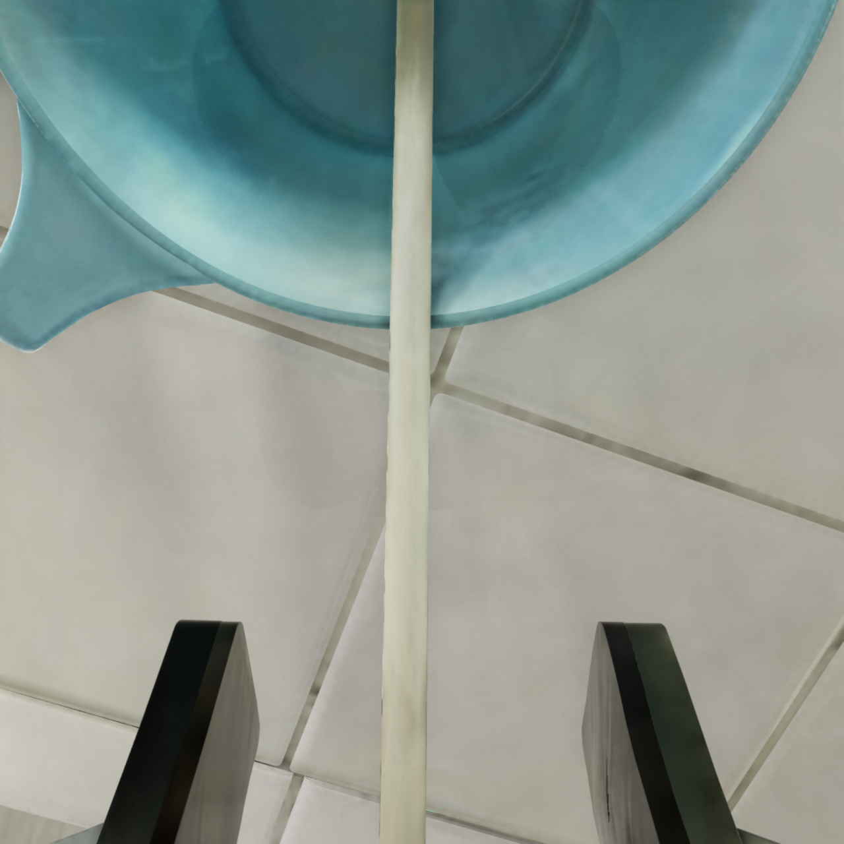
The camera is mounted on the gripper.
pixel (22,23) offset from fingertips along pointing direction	0.036 m
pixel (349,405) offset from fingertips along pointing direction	0.081 m
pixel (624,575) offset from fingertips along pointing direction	0.073 m
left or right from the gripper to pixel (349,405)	Left
